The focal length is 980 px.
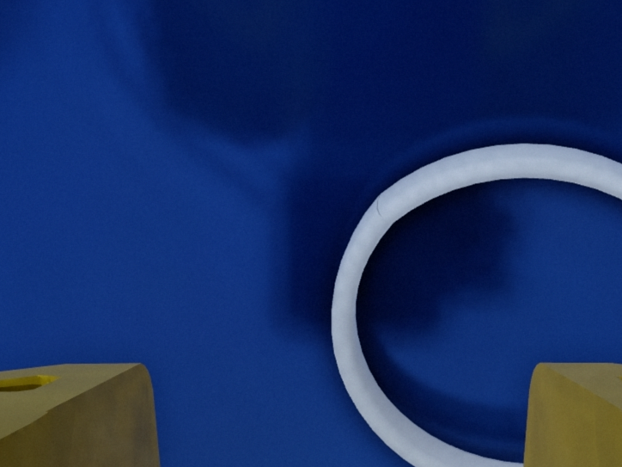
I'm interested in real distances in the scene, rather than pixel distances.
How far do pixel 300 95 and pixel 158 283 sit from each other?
0.029 metres

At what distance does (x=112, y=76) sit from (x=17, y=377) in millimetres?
46

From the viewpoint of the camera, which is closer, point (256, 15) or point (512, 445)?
point (256, 15)

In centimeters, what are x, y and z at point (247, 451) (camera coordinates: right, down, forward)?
(-0.8, 2.8, 12.4)

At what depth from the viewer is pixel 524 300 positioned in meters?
0.110

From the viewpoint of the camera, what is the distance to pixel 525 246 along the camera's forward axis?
107 mm

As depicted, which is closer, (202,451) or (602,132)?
(602,132)

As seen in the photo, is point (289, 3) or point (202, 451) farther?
point (202, 451)

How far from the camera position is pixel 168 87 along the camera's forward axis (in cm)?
10.2

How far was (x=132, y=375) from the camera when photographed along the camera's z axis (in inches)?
2.72

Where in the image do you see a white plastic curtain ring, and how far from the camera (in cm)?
(435, 460), 11.3 cm

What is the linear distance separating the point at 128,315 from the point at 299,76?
0.119 feet

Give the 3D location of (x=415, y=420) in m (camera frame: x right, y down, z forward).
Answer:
(0.013, 0.023, 0.119)

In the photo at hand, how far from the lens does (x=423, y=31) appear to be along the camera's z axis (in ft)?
0.318

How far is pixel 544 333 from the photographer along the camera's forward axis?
0.367 ft

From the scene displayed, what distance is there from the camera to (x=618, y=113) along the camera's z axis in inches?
3.89

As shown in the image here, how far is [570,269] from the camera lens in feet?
0.353

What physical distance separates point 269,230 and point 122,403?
45 mm
